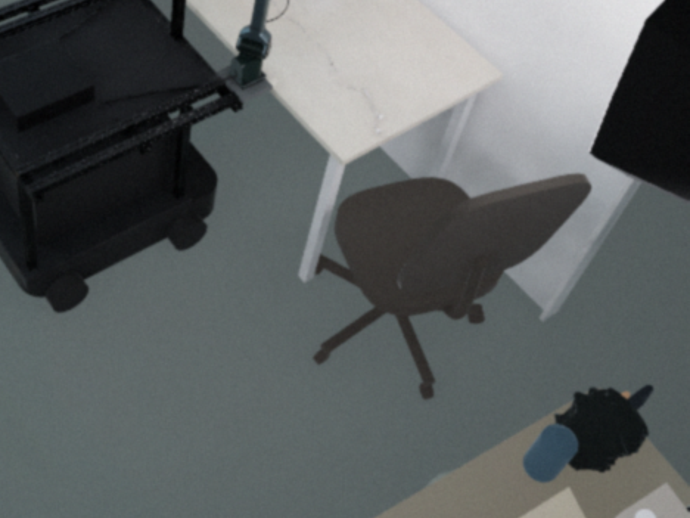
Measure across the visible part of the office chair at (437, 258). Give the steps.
Real size: about 51.9 cm
Edges: (354, 194), (484, 295)
Size in the image = sqrt((484 - 354)^2 + (295 - 194)^2) = 165 px
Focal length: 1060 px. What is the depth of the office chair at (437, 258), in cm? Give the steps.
Distance from the camera = focal length * real size / size in the image = 1060 * 51.9 / 165 = 333.4 cm
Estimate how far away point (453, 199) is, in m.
3.460
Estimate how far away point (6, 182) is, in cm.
349.3
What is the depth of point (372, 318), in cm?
358.7
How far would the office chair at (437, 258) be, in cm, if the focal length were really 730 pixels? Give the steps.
Distance from the camera = focal length * real size / size in the image = 730 * 51.9 / 165 = 229.6 cm
